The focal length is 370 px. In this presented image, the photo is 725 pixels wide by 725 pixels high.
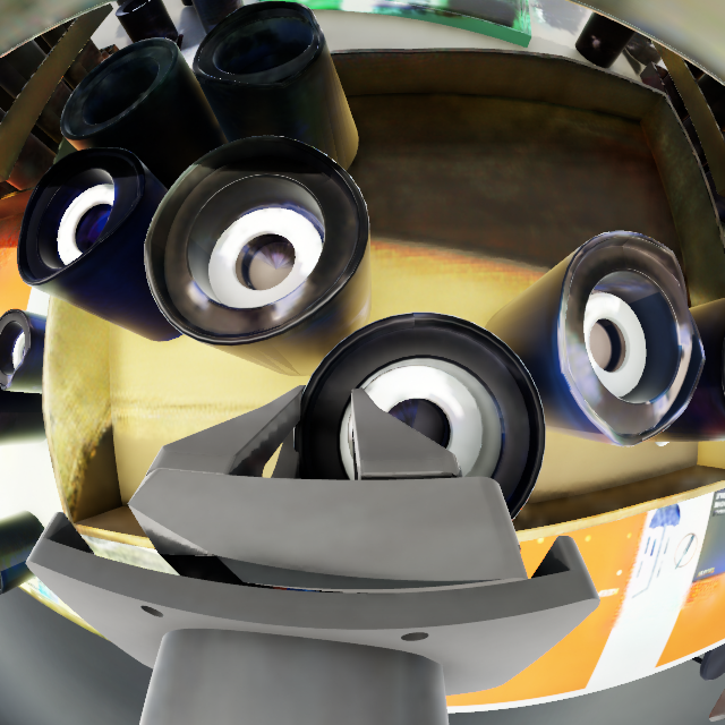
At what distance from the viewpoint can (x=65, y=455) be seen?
191 mm

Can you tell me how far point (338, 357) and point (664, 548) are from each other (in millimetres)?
564

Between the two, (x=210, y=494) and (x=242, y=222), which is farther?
(x=242, y=222)

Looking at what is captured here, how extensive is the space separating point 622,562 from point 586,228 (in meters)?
0.42

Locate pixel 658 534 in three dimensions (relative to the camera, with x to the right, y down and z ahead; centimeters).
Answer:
(41.2, 23.9, 36.4)

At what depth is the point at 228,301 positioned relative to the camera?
0.16 meters

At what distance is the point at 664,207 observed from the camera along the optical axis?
0.25 m

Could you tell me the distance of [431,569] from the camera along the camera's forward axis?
48 millimetres

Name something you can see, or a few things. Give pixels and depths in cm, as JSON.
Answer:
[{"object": "dark hollow cylinder", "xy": [246, 225], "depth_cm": 16.6}]

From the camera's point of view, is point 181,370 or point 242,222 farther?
point 181,370

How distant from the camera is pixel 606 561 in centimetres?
36.3

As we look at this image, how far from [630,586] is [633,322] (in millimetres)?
450

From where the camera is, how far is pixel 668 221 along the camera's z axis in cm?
25.2

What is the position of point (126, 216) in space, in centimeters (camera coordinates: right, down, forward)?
(-11.0, -6.8, 14.0)

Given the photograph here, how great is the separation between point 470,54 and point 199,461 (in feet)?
1.07

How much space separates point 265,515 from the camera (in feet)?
0.19

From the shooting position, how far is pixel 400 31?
0.44 meters

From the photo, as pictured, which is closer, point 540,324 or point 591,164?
point 540,324
